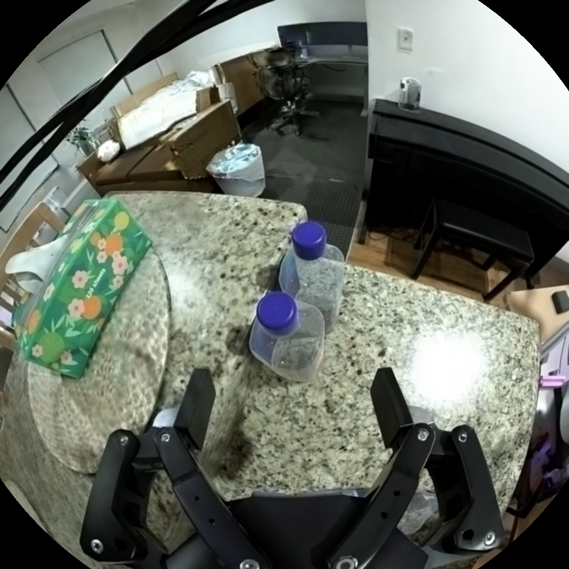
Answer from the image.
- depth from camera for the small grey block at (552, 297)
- Approximately 35.6 cm
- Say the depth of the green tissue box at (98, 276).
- Approximately 23.2 cm
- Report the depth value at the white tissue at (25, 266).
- Approximately 16.2 cm
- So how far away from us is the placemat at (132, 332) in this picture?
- Approximately 24.0 cm
